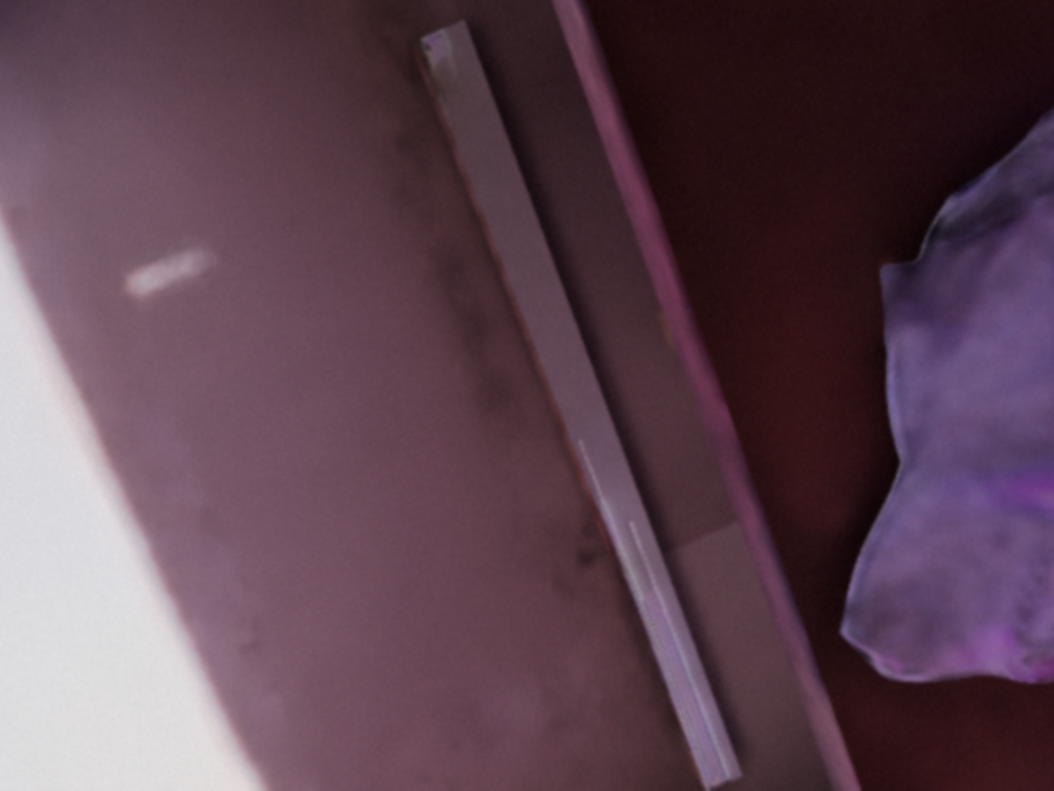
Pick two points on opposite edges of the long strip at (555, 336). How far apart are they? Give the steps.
Physical size ≈ 101.1 cm
Edge pixels: (437, 31), (729, 782)
Size in the image = √((729 - 437)² + (782 - 31)²) = 806 px
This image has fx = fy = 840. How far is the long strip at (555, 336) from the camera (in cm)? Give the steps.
Distance = focal length × physical size / size in the image = 840 × 101.1 / 806 = 105.4 cm
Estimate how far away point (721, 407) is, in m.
0.222
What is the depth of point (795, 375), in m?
0.222
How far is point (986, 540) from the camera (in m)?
0.197
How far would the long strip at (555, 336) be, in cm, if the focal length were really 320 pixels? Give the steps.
Distance = focal length × physical size / size in the image = 320 × 101.1 / 806 = 40.1 cm
